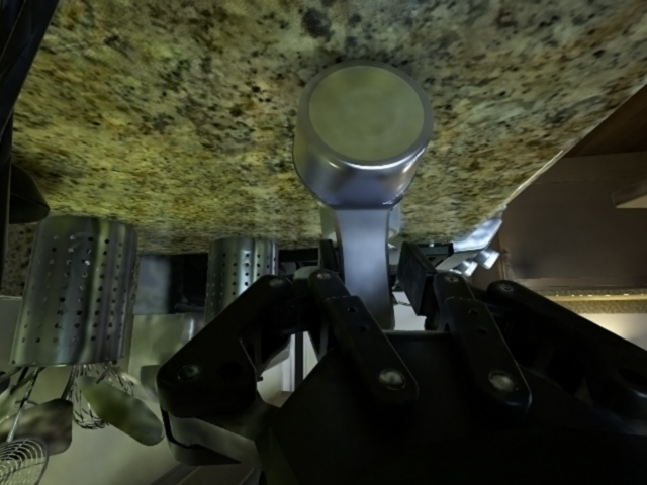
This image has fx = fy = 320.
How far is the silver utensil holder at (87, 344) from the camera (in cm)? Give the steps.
True span ~ 17.8 cm
Edges: (65, 365), (83, 216)
Span in the image = sqrt((83 - 65)**2 + (365 - 216)**2) = 150 px
Distance from the camera = focal length * true span / span in the image = 320 * 17.8 / 150 = 38.0 cm
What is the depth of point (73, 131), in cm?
22.9
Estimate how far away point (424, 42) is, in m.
0.156
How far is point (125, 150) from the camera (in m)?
0.254
